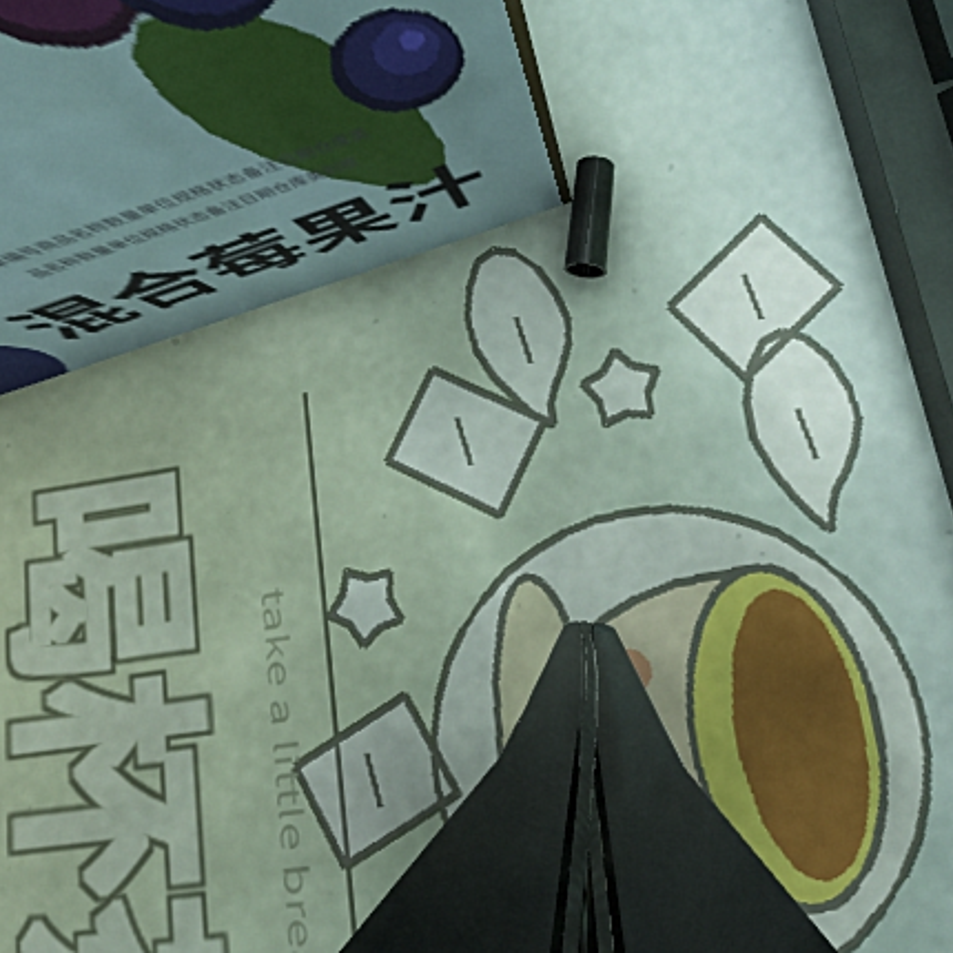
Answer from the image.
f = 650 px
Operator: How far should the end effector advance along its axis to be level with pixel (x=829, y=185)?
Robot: 9.0 cm.
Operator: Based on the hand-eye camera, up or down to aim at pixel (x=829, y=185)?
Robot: Up.
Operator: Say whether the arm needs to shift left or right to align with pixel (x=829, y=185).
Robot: Right.
